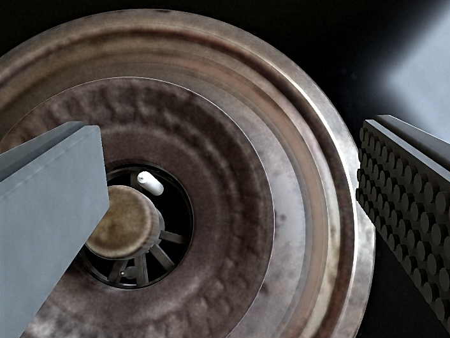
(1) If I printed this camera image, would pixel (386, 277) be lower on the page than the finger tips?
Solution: Yes
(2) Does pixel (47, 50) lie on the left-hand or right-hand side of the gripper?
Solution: Left
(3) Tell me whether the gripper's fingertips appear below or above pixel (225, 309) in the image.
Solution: Above
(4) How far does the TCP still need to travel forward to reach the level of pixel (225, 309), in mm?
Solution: 38 millimeters
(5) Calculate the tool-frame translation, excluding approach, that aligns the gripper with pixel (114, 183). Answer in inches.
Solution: 2.2 inches left, 1.5 inches down
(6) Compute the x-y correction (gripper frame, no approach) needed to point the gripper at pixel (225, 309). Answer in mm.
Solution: 3 millimeters left, 72 millimeters down
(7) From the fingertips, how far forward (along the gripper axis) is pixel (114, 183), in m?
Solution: 0.089 meters
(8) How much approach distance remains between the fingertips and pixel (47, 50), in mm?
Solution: 113 millimeters
